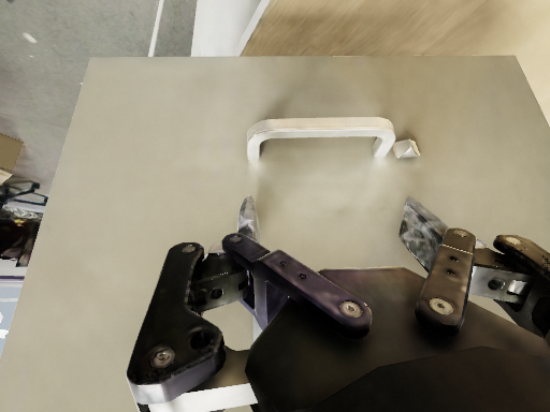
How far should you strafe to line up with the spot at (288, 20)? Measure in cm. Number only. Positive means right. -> -0.6
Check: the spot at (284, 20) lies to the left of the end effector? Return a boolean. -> true
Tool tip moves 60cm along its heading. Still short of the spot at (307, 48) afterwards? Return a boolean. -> false
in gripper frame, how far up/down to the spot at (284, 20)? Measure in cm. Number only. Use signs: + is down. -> -13.7
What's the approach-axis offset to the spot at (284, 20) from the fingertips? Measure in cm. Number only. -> 22.6
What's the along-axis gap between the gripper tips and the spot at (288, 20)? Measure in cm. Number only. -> 22.6
